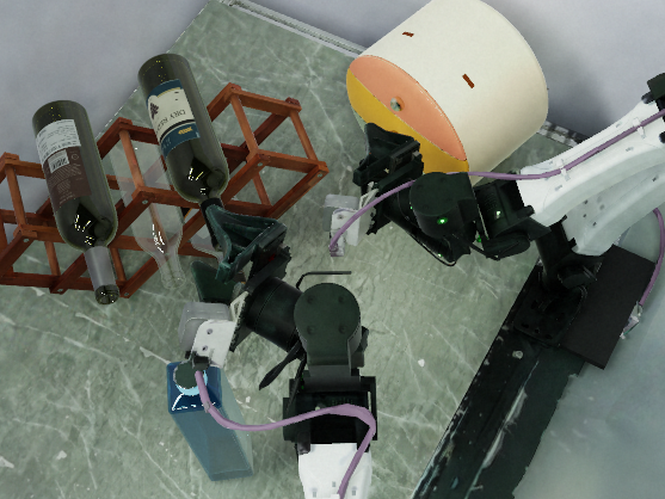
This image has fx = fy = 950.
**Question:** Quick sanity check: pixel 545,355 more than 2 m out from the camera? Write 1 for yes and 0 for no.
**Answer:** 0

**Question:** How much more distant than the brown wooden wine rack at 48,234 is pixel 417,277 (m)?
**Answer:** 0.18 m.

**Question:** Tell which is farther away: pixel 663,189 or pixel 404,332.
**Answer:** Pixel 404,332.

